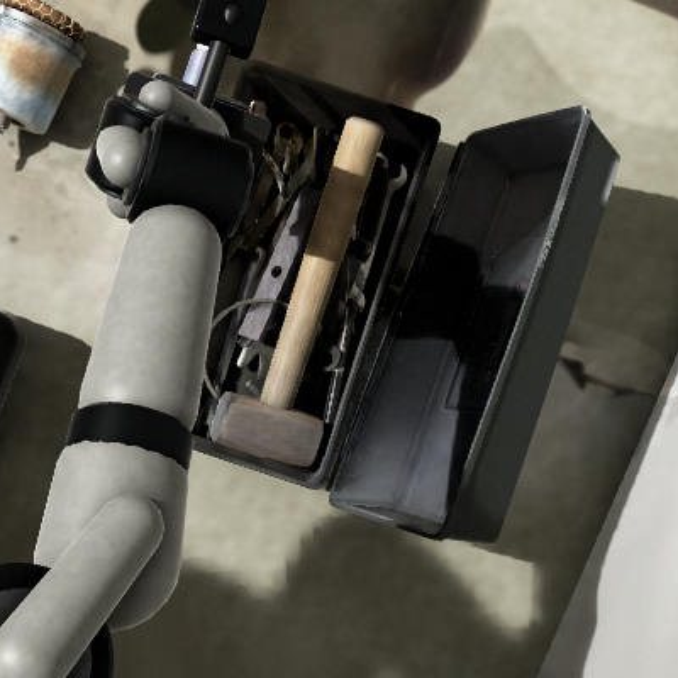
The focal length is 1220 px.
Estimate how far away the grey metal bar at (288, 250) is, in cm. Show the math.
Real size ≈ 10.4 cm
Edge pixels: (267, 298), (315, 190)
Apparent size = √((315 - 267)² + (298 - 190)²) = 118 px
Distance from the camera = focal length × real size / apparent size = 1220 × 10.4 / 118 = 107.5 cm
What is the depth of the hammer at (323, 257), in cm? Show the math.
Real size ≈ 29.6 cm
Edge pixels: (258, 455), (370, 120)
Apparent size = √((370 - 258)² + (455 - 120)²) = 353 px
Distance from the camera = focal length × real size / apparent size = 1220 × 29.6 / 353 = 102.3 cm
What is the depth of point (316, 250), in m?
1.029
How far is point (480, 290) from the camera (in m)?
1.034
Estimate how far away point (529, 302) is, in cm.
87.7
